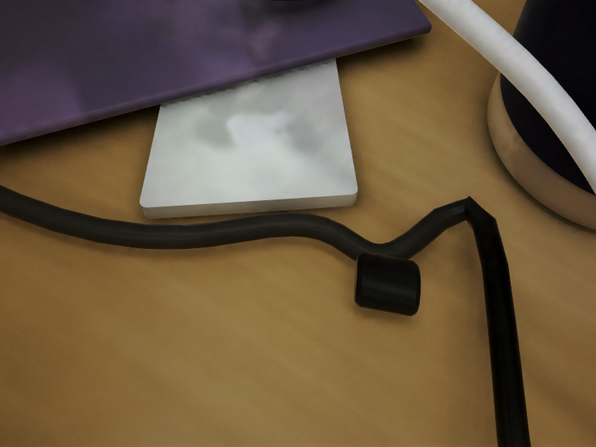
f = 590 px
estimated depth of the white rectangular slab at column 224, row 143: 7 in
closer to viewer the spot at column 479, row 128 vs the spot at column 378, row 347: the spot at column 378, row 347
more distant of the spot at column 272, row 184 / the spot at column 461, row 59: the spot at column 461, row 59
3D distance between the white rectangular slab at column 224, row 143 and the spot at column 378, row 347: 3 in
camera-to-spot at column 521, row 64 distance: 4 in
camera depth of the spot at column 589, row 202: 6 in
